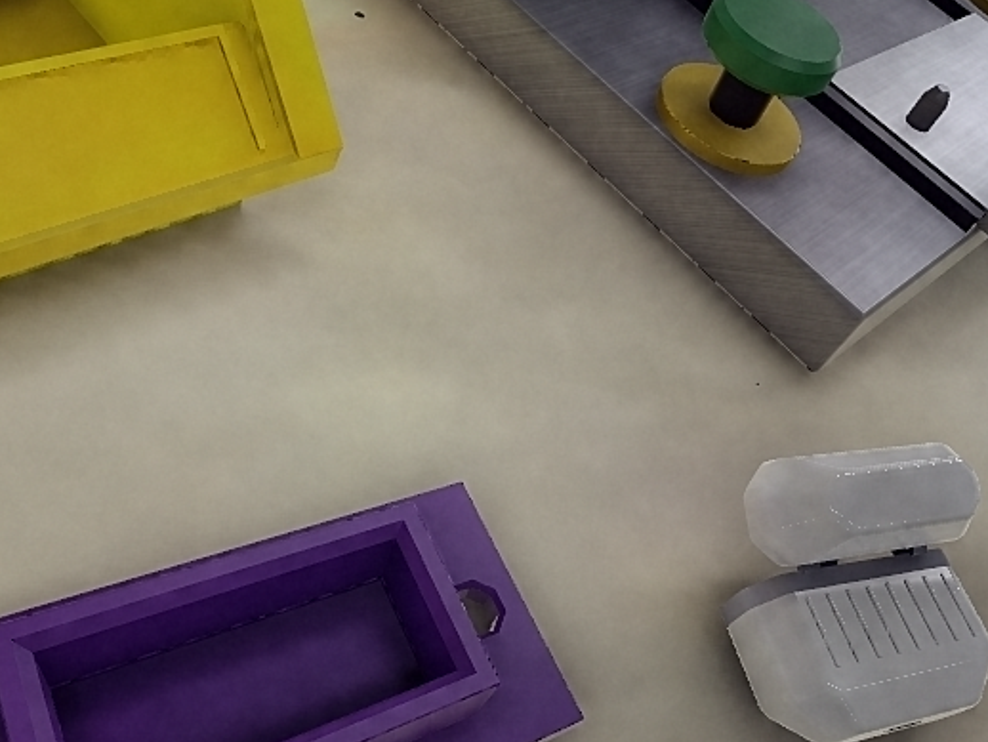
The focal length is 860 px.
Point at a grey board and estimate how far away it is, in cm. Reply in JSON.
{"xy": [906, 109], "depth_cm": 26.1}
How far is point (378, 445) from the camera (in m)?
0.181
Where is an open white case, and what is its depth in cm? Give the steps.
Location: (834, 685)
Opposite edges: (839, 452), (868, 738)
Apparent span = sqrt((868 - 839)**2 + (738 - 452)**2) = 287 px
Physical span ~ 5.3 cm
Distance = focal length * physical span / apparent span = 860 * 5.3 / 287 = 15.9 cm
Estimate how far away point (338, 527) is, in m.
0.142
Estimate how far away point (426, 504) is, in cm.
16.8
